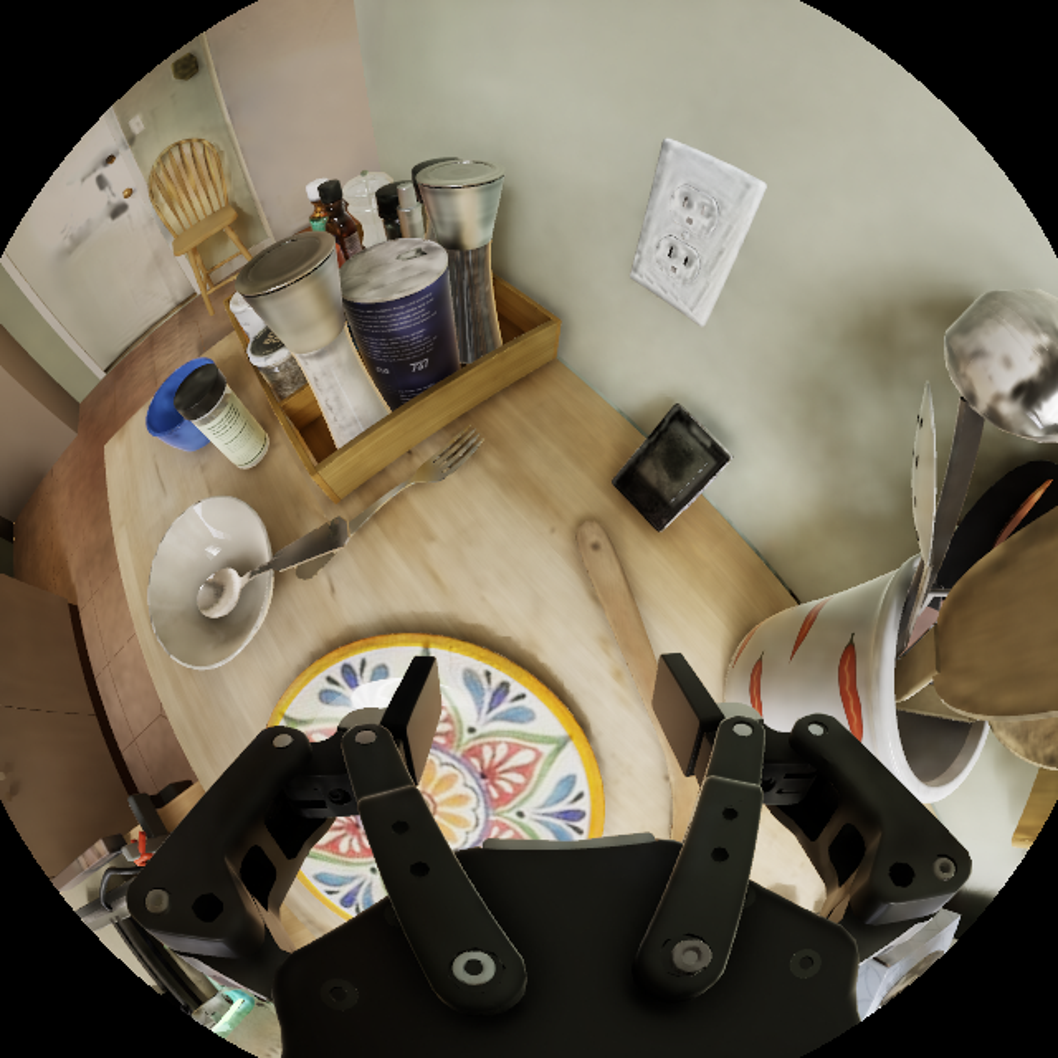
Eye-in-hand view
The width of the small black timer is 6 cm.
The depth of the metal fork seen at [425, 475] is 34 cm.
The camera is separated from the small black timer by 32 cm.
